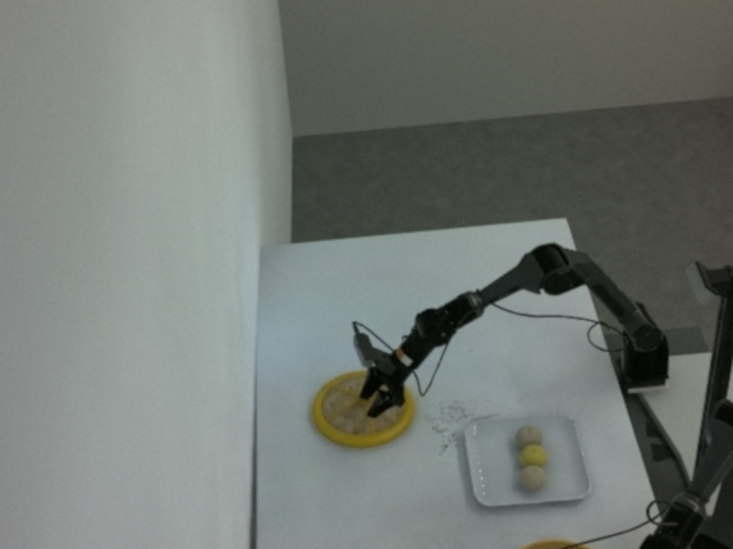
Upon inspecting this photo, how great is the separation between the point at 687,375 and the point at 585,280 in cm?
42.7

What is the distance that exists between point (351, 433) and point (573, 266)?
56.4 centimetres

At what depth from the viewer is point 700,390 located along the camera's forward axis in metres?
2.87

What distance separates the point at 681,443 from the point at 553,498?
32.7 cm

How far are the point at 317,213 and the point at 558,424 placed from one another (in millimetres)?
1983

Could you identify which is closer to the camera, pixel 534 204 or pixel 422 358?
pixel 422 358

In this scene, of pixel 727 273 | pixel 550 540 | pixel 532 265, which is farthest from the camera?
pixel 532 265

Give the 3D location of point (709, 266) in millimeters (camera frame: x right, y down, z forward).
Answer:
(1074, -24, 4273)

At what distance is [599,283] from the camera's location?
267.4 centimetres

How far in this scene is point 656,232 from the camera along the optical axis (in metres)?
4.42

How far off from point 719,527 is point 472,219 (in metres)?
2.31

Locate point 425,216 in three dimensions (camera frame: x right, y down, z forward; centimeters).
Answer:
(19.7, -19.2, 454.4)

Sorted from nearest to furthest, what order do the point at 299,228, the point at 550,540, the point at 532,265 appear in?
1. the point at 550,540
2. the point at 532,265
3. the point at 299,228

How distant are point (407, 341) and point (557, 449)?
1.227ft

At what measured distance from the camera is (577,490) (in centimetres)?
262.4

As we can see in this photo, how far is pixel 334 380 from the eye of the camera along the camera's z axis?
9.421 ft

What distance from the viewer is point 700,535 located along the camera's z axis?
7.686 ft

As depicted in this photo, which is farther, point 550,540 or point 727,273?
point 550,540

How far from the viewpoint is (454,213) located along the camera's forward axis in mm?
4552

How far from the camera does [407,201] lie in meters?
4.62

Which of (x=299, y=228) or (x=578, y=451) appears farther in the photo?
(x=299, y=228)

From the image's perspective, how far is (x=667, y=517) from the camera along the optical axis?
83.29 inches

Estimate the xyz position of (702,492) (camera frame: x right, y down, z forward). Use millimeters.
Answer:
(524, 339, 2122)
